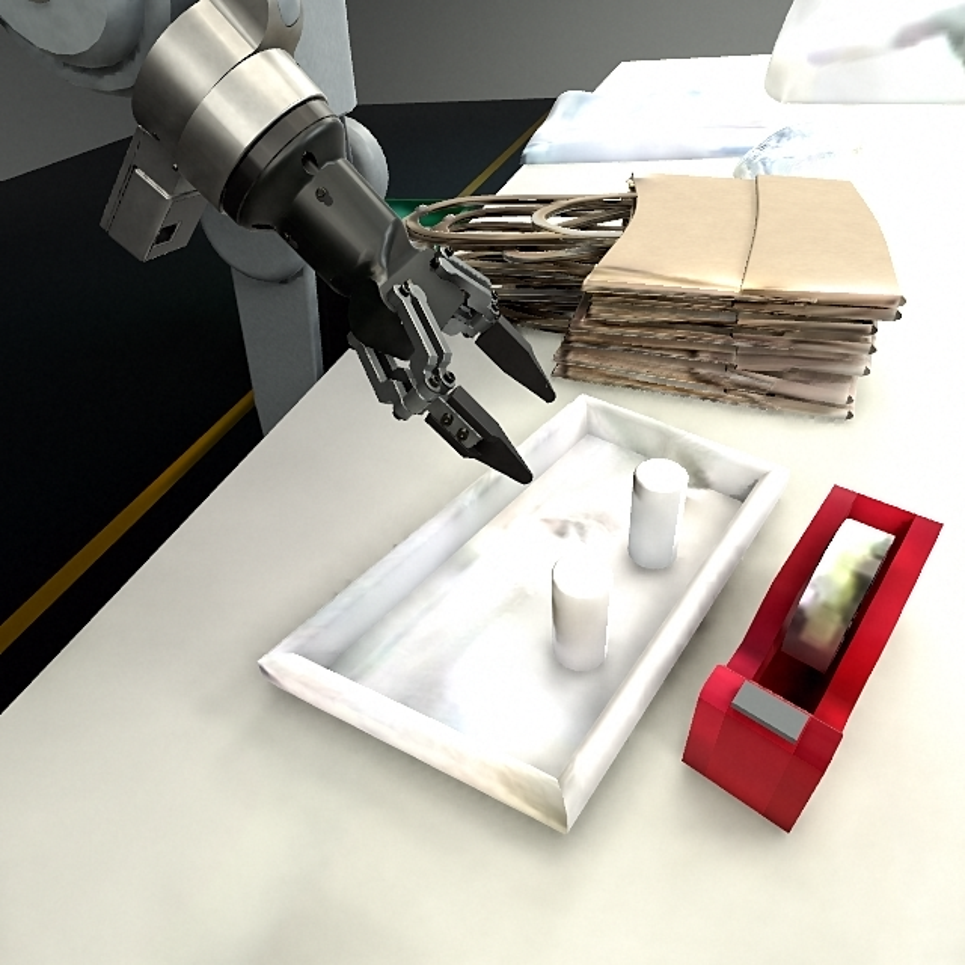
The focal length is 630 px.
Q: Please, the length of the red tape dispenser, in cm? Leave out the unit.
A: 19.7
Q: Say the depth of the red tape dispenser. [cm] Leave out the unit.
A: 29.2
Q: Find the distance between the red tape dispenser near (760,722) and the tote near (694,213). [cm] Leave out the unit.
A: 61.4
